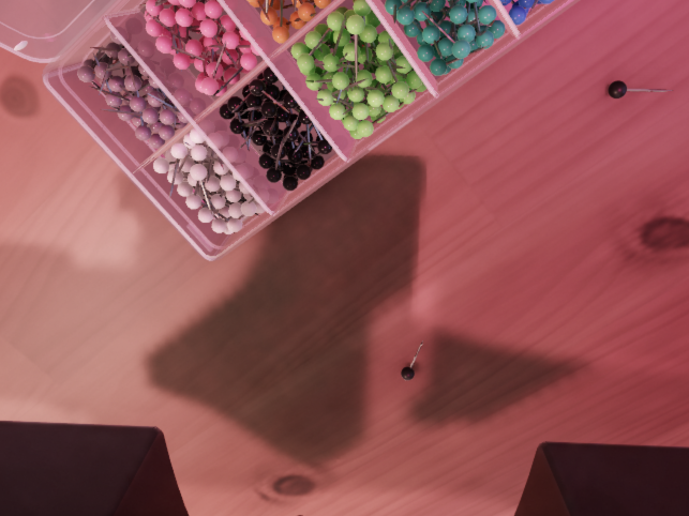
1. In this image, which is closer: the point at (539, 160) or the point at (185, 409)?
the point at (539, 160)
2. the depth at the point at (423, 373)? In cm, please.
20.2 centimetres
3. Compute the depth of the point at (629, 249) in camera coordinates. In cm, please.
17.5 centimetres
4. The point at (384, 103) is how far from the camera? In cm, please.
15.5 centimetres
